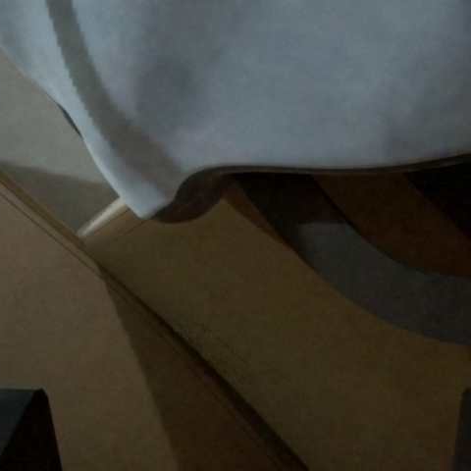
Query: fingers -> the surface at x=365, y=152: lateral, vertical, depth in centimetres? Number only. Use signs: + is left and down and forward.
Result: [-1.4, -3.8, 0.5]
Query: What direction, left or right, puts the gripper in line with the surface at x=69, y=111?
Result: left
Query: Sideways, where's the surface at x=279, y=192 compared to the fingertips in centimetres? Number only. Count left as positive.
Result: -0.4
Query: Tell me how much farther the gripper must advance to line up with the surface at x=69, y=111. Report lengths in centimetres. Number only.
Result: 3.8
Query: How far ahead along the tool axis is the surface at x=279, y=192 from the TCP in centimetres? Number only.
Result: 3.9
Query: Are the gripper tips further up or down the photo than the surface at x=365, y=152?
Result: down
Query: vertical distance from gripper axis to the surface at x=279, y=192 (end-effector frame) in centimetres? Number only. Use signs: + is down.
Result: -2.1
